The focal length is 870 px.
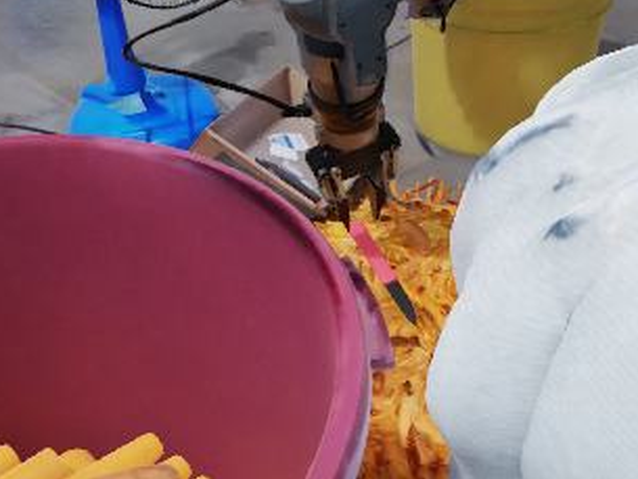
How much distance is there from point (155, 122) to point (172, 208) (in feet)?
3.514

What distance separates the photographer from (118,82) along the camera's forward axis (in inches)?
63.10

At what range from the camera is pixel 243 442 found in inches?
26.62

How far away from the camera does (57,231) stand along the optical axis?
0.616 meters

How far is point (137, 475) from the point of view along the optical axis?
602 millimetres

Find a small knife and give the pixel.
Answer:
[396, 289]

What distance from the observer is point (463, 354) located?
401 mm

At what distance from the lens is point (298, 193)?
1336 mm

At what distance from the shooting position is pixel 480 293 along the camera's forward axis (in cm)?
40.2

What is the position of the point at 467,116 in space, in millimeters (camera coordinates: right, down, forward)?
(252, -208, 1509)

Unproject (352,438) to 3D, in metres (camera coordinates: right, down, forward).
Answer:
(0.014, 0.083, 0.359)

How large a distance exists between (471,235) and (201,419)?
0.338m

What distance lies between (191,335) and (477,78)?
951mm

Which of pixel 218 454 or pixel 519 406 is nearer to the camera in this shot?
pixel 519 406

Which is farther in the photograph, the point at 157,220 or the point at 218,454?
the point at 218,454

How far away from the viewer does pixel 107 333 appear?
0.669 m

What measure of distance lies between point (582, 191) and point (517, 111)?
112.8cm
